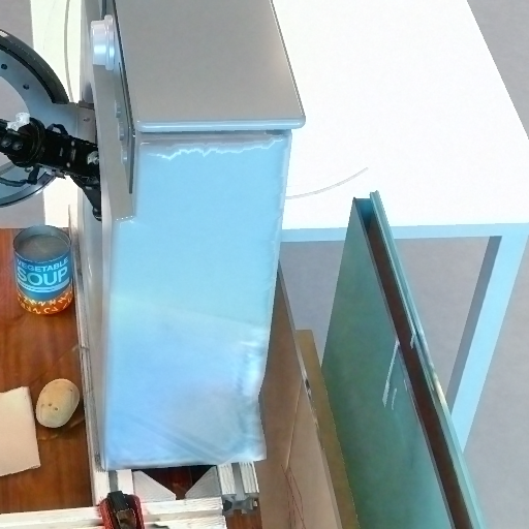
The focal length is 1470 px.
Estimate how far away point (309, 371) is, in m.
1.725
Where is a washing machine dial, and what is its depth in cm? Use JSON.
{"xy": [98, 54], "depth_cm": 133.8}
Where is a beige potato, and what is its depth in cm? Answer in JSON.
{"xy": [54, 397], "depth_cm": 156.1}
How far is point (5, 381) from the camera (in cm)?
161.3
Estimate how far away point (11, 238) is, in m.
1.781
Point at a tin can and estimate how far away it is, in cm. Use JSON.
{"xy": [43, 293], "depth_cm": 167.0}
